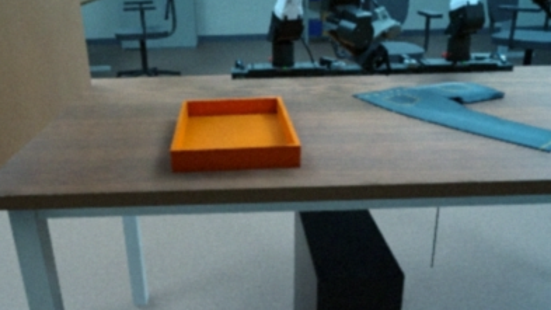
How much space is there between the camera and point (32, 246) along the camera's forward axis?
84.4cm

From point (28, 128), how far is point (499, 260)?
1677 mm

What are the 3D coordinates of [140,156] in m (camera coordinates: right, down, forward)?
(-0.238, 0.002, 0.909)

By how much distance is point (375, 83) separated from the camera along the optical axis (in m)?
1.40

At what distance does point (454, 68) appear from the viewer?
1.49 m

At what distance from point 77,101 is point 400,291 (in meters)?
0.88

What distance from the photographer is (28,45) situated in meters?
1.00

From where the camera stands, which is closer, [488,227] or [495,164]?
[495,164]

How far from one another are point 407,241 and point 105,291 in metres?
1.15

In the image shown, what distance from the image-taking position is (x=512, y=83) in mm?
1376

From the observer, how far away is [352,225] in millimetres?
1335

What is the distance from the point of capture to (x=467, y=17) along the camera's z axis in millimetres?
1422

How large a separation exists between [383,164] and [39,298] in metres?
0.63

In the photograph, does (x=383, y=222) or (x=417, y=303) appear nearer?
(x=417, y=303)

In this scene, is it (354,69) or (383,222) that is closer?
(354,69)

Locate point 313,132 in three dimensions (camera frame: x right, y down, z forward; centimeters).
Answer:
(7.4, -4.4, 102.3)

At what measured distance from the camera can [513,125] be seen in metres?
1.03
